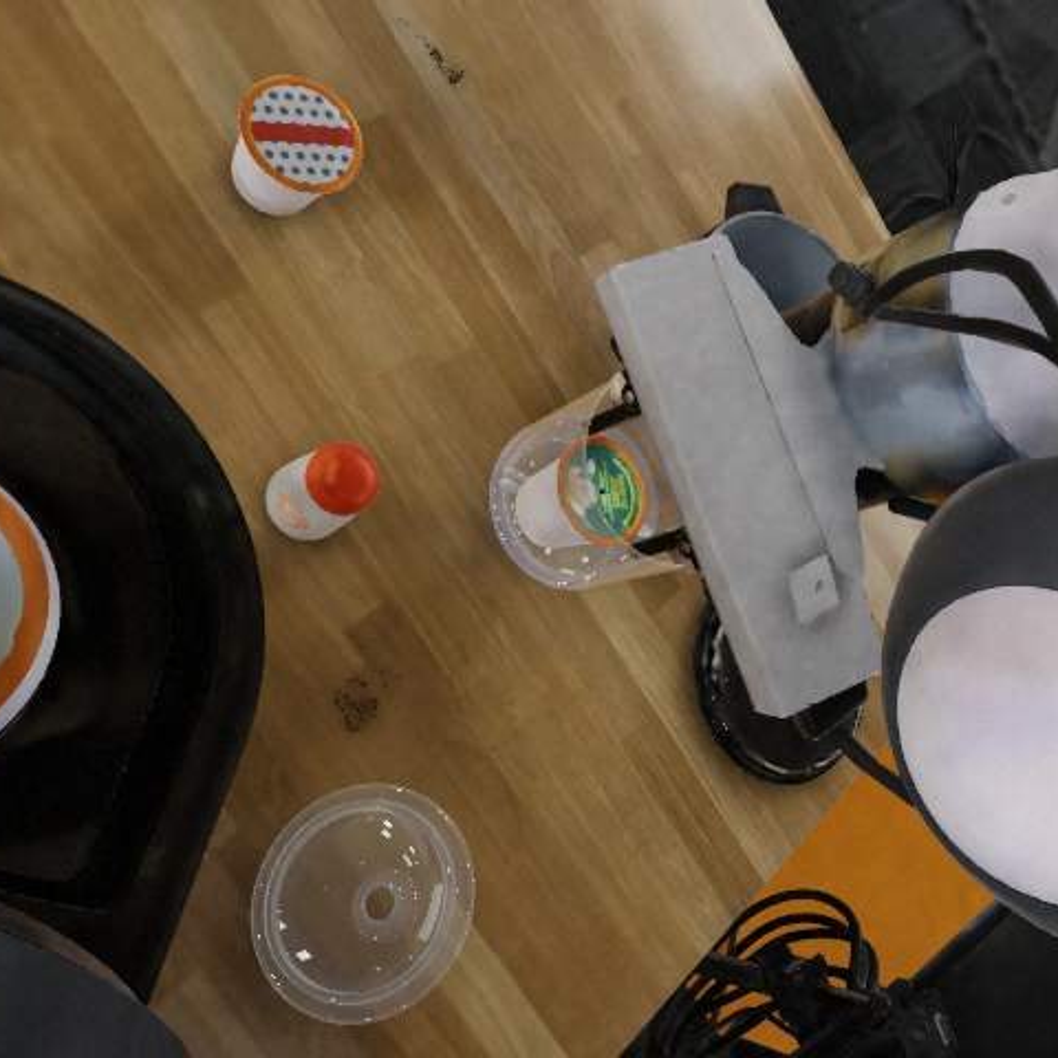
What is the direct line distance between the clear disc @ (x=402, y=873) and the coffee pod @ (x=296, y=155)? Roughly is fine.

29cm

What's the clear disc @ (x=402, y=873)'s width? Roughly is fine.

9cm

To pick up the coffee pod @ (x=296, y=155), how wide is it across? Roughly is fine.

6cm

